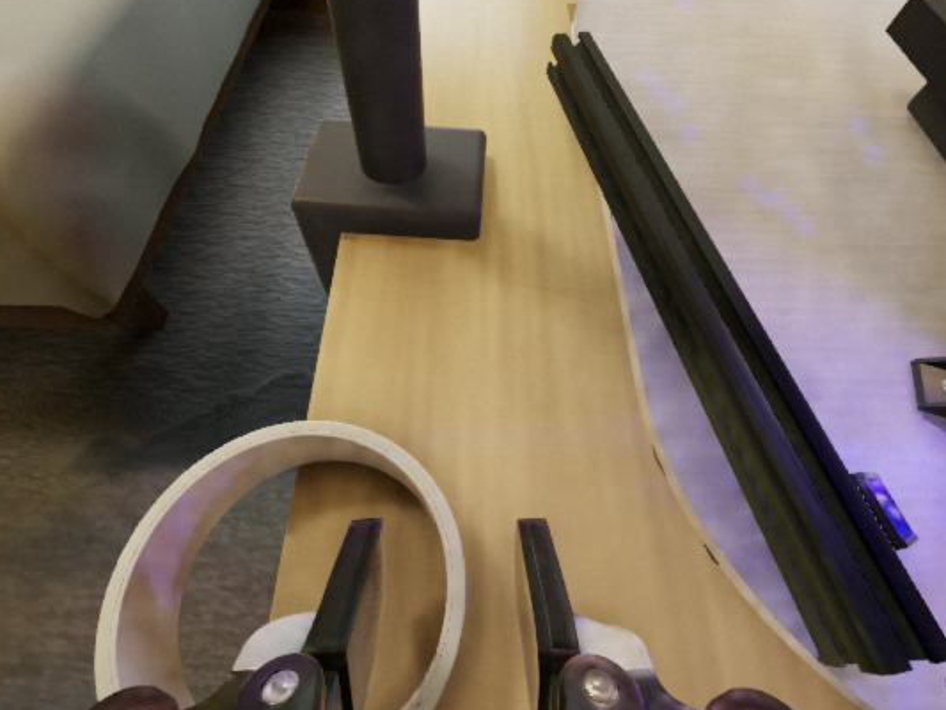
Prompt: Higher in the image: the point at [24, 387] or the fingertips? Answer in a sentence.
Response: The point at [24, 387] is higher in the image.

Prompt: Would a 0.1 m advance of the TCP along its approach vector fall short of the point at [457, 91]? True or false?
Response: True

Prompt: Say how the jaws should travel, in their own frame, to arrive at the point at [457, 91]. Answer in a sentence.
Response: The gripper should go 0.001 m left, 0.155 m up and 0.179 m forward.

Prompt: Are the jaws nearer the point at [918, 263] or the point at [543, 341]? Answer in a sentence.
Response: Comparing the point at [918, 263] with the point at [543, 341], the fingertips are nearer to the point at [543, 341].

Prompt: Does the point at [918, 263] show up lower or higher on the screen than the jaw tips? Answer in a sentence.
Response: The point at [918, 263] is higher in the photo.

